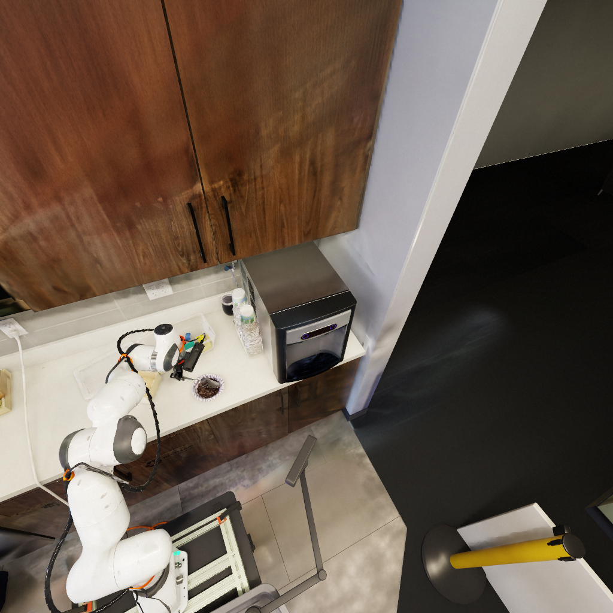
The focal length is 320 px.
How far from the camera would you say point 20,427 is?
136.6 centimetres

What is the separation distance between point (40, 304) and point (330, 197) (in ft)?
3.42

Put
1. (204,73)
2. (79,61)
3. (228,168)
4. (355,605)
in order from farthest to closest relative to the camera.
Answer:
(355,605)
(228,168)
(204,73)
(79,61)

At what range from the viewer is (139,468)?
1.54m

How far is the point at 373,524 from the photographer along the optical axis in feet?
6.26

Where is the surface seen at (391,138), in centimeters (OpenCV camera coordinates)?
(28.1, -55.6, 105.0)

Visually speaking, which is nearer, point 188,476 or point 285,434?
point 188,476

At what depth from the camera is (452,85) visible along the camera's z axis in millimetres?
797

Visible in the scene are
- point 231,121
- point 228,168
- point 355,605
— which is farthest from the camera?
point 355,605

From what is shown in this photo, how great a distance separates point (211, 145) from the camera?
0.90 metres

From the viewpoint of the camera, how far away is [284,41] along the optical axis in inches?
31.42

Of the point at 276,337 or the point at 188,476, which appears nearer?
the point at 276,337

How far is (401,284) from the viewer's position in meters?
1.28

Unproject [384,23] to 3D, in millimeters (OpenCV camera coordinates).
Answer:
(213, -774, 866)

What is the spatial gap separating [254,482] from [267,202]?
69.46 inches

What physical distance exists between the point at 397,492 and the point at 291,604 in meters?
0.84

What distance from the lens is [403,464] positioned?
2139 millimetres

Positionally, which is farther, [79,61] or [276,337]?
[276,337]

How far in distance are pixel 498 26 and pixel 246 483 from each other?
2.33m

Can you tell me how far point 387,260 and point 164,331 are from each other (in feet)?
2.99

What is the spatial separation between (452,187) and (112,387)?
1.19 meters

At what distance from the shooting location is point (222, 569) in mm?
1127

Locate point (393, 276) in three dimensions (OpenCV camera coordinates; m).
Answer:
(0.349, -0.119, 1.269)
